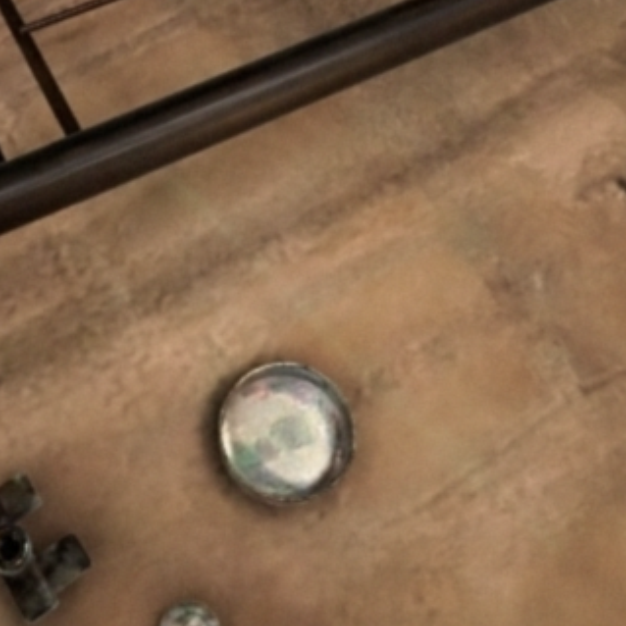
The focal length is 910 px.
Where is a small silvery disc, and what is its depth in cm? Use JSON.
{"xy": [273, 446], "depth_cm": 30.0}
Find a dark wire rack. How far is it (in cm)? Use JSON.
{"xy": [271, 81], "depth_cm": 20.0}
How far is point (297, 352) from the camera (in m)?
0.32
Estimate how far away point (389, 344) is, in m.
0.32
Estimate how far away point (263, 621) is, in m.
0.28
